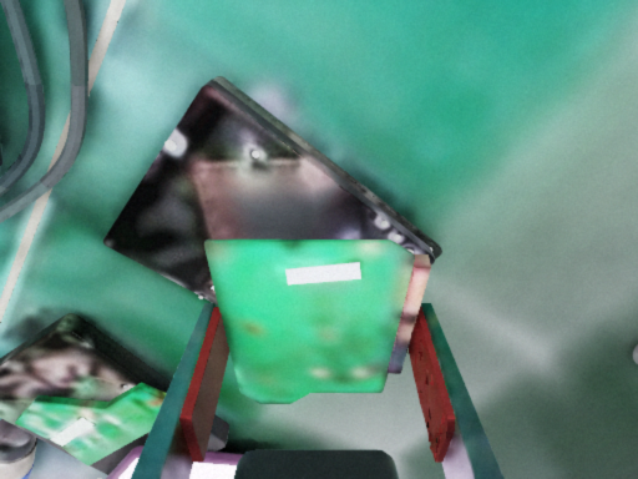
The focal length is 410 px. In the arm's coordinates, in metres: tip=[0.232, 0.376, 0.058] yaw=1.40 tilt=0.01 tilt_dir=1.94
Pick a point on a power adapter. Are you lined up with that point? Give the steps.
Power adapter: at (75, 86)
Going straight down, the gripper lands at: (317, 235)
Gap right in the image ≈ -0.097 m
Gap up in the image ≈ 0.068 m
Image right, in the arm's axes = (cos(yaw), sin(yaw)) = (cos(1.40), sin(1.40)) = (0.170, 0.985)
Image up, in the arm's axes = (-sin(yaw), cos(yaw)) = (-0.985, 0.170)
Move = gap right × image right + gap up × image up = -0.097 × (0.170, 0.985) + 0.068 × (-0.985, 0.170) = (-0.083, -0.084) m
Target = tip + move = (0.232, 0.376) + (-0.083, -0.084) = (0.149, 0.292) m
Distance to move = √((-0.083)² + (-0.084)²) = 0.118 m
Lined up (within 0.02 m)? 0.118 ≥ 0.02, so no
